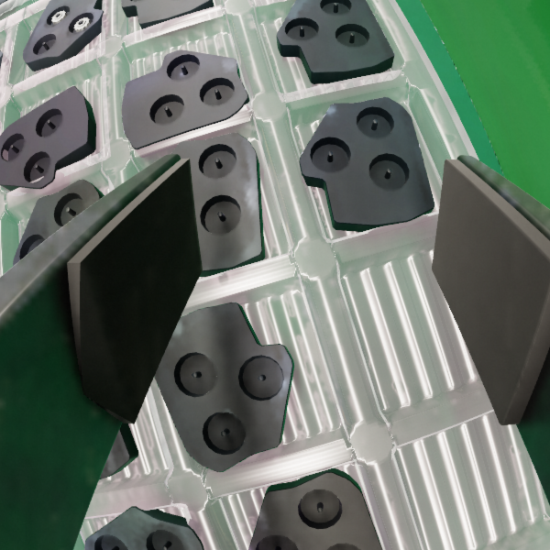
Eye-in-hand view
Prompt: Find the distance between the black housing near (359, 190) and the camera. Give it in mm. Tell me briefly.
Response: 132 mm or so.

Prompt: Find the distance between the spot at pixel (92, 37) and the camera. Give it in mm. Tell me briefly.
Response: 167 mm or so.

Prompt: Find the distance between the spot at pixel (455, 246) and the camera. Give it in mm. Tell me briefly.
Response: 81 mm or so.

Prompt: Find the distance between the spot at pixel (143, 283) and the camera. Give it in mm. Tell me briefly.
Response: 69 mm or so.

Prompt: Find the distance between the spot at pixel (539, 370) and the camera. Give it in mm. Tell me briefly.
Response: 50 mm or so.

